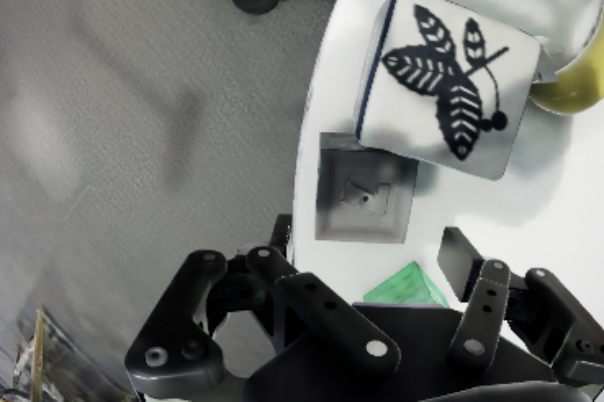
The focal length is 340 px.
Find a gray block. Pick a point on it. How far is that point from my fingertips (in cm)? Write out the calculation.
Where the fingertips would meet: pixel (366, 229), depth: about 16.9 cm
Gray block: pixel (372, 206), depth: about 18.6 cm
Forward = object depth - fingertip depth = 18.6 - 16.9 = 1.7 cm
Right of the fingertips: about 0.7 cm
Down from the fingertips: about -1.1 cm
Distance = sqrt(forward^2 + right^2 + down^2) = sqrt(1.7^2 + 0.7^2 + (-1.1)^2) = 2.1 cm
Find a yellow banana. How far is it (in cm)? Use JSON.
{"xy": [598, 59], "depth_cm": 15.7}
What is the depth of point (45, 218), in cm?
111.7
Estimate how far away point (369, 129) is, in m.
0.143
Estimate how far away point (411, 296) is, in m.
0.229
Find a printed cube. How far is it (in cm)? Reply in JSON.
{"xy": [432, 80], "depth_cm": 13.2}
